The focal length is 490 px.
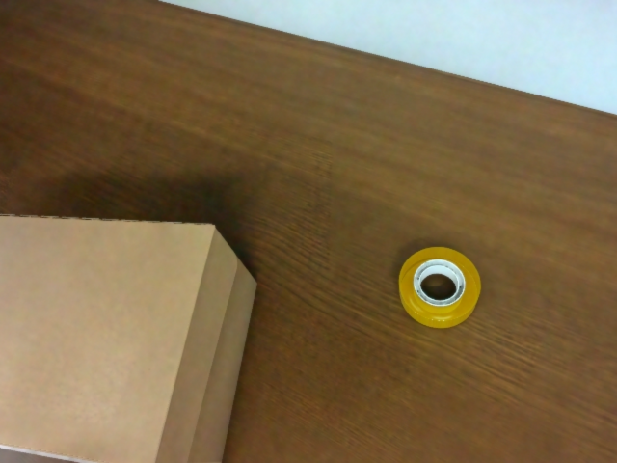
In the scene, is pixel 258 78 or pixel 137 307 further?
pixel 258 78

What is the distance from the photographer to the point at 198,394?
0.280 metres

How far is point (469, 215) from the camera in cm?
37.5

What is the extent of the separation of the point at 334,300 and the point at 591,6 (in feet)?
0.881

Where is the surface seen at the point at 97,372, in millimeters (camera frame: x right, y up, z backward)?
(-115, -77, -265)

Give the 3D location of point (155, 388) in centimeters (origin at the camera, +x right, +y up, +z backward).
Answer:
(-8.0, -8.2, -25.5)

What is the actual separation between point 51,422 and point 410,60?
399 millimetres

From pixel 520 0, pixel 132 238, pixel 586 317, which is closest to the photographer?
pixel 132 238

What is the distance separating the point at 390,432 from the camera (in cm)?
31.7

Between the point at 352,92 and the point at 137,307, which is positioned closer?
the point at 137,307

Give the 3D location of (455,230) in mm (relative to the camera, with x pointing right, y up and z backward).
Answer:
(113, 1, -372)

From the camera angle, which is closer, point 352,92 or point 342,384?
point 342,384

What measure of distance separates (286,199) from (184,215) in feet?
0.303

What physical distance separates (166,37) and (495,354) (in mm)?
464

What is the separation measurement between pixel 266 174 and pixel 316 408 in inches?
7.95

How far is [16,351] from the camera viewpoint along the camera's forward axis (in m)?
0.281

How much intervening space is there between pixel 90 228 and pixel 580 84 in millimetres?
379

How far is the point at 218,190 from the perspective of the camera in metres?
0.431

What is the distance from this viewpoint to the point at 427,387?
32.5 centimetres

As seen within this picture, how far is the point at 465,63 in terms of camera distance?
422 mm

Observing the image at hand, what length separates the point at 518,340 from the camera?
328mm

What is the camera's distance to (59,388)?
10.45 inches

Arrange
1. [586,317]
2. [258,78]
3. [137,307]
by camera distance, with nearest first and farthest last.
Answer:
[137,307] → [586,317] → [258,78]
